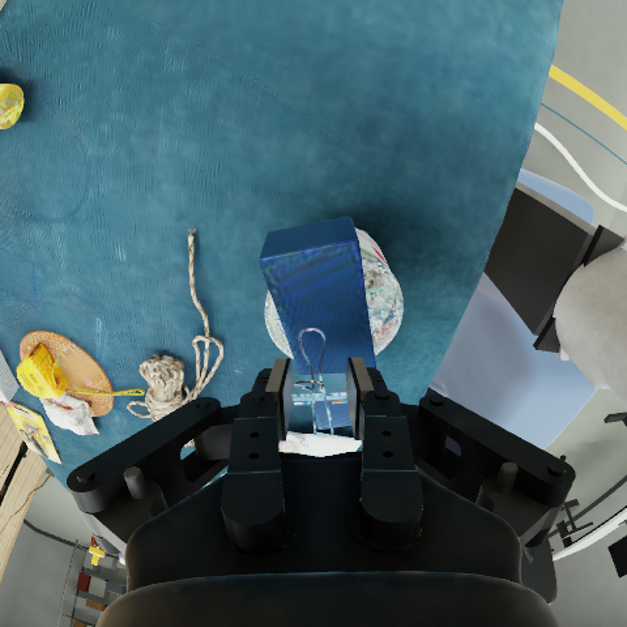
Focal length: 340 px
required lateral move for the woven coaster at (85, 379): left
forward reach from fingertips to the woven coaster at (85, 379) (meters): 0.202
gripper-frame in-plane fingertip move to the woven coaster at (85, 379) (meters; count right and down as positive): (-0.308, 0.104)
